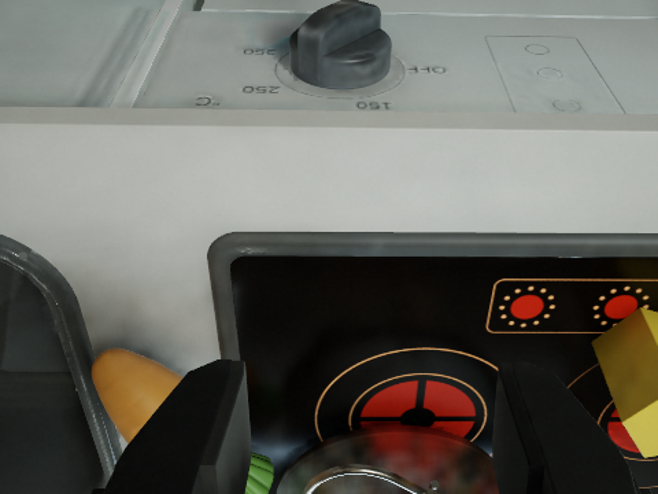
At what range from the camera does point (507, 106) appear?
26.6 cm

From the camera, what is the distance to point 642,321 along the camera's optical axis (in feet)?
0.889

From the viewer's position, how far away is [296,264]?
0.264 meters

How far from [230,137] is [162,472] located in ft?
0.452

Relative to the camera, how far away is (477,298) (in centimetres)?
27.4

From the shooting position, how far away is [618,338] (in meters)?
0.277

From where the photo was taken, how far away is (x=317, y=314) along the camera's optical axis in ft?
0.917

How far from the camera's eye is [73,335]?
284 millimetres

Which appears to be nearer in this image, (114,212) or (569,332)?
(114,212)

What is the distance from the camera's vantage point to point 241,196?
0.819 ft

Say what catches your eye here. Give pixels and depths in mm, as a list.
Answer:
- oven knob [357, 54]: 270 mm

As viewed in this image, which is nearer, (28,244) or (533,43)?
(28,244)

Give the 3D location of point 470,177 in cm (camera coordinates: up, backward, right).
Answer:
(2.4, -24.4, 4.8)

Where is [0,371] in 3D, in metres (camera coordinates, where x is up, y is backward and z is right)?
(-0.066, -0.394, -0.175)

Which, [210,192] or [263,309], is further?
[263,309]

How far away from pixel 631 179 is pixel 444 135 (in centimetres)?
6.8

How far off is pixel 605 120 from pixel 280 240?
0.119 meters
